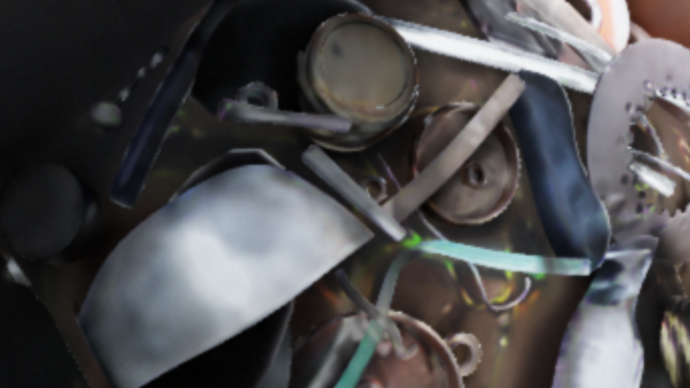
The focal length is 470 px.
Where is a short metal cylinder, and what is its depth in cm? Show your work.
Position in the image: (342, 61)
Edges: (356, 12), (356, 150)
Size in pixels = 150 - 12 = 138 px
Actual size ≈ 4.5 cm
Distance = focal length · actual size / size in pixels = 470 · 4.5 / 138 = 15.3 cm
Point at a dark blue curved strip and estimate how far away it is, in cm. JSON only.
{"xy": [542, 113], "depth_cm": 16.1}
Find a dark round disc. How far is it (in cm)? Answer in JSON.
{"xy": [61, 222], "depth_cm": 12.4}
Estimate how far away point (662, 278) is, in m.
0.15
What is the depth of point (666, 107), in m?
0.18
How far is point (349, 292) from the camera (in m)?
0.13
